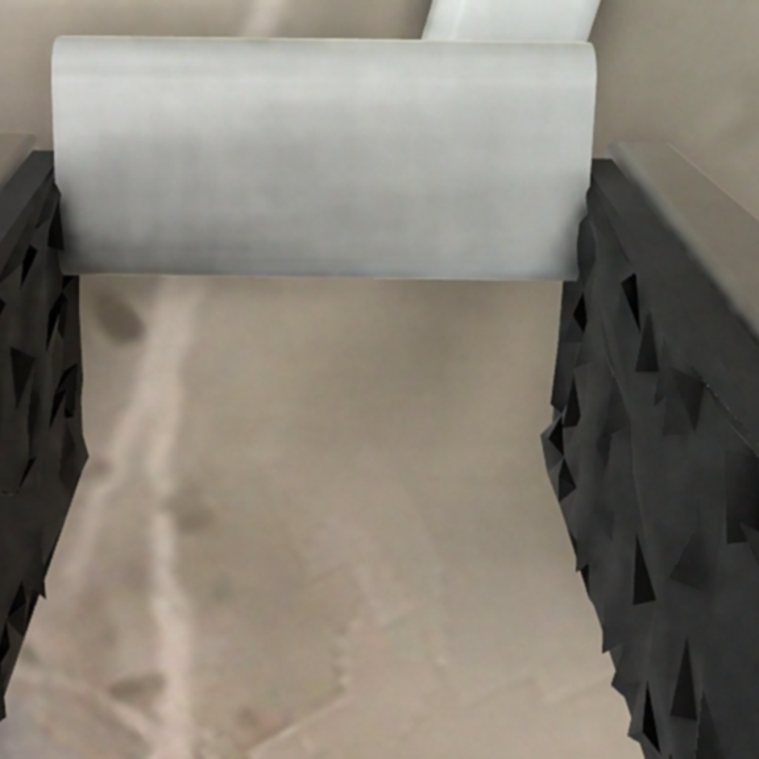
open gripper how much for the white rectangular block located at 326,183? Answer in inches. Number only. 0.6
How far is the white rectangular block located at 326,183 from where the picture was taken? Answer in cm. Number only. 8.4
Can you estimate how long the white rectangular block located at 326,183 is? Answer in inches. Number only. 1.2
